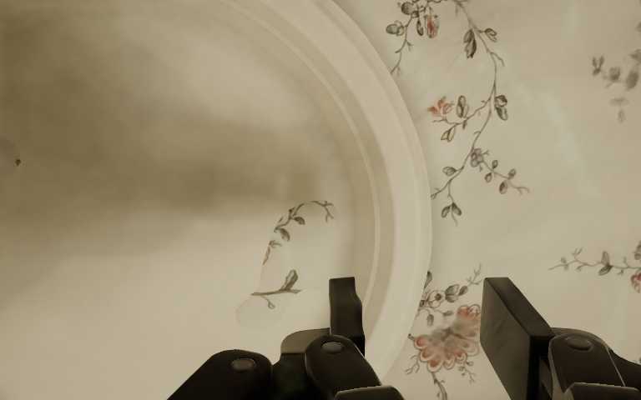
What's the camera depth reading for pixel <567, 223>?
10.9 in
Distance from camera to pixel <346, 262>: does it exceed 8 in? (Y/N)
Y
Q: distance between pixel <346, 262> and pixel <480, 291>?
2.8 in
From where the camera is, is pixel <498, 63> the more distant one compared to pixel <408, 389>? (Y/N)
N
